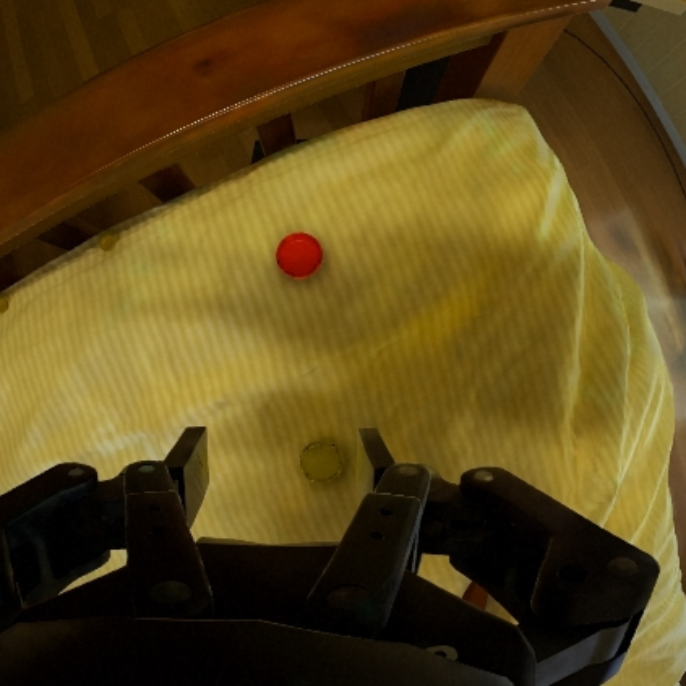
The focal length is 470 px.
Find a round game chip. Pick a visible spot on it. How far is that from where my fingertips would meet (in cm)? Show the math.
Where the fingertips would meet: at (282, 454), depth ~ 16.0 cm
Round game chip: at (295, 253), depth ~ 32.4 cm
Ahead = object depth - fingertip depth = 32.4 - 16.0 = 16.4 cm
Right of the fingertips ~ 0.4 cm
Down from the fingertips ~ -8.5 cm
Straight-line distance = sqrt(ahead**2 + right**2 + down**2) = sqrt(16.4**2 + 0.4**2 + (-8.5)**2) = 18.5 cm
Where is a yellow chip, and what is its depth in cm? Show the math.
Position in the image: (330, 464)
Edges: (300, 462), (343, 462)
Size in pixels = 343 - 300 = 43 px
True size ~ 3.1 cm
Depth = focal length * true size / size in pixels = 470 * 3.1 / 43 = 33.9 cm
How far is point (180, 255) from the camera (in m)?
0.343
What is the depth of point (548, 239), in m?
0.302
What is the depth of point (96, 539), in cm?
10.2
